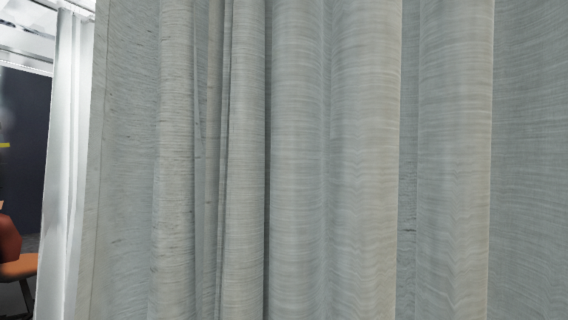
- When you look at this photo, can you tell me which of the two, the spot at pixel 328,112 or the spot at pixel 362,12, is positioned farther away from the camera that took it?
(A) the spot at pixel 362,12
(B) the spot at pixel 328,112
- B
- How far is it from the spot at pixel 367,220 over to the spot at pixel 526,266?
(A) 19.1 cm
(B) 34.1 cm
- A
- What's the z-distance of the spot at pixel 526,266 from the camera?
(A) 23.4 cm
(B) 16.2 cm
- A
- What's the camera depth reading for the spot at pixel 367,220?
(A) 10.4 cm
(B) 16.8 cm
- B
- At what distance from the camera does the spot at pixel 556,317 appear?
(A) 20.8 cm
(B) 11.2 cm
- A
